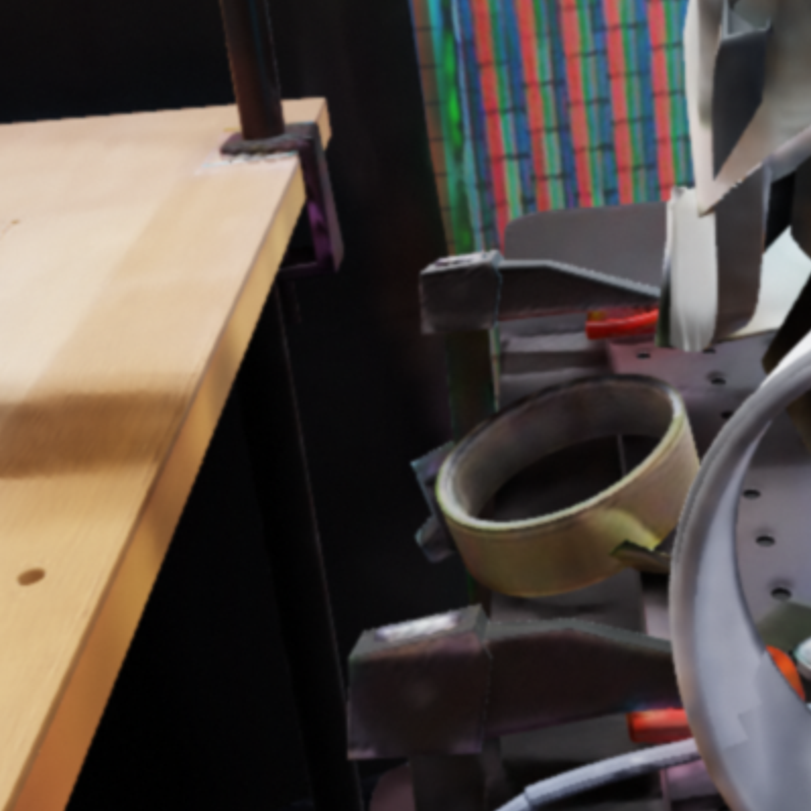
Would the tape roll at <612, 531> go between two walls 5 in apart? Return a boolean.
True

Tell me the distance from the viewpoint to the tape roll at <612, 531>.
14.4 in

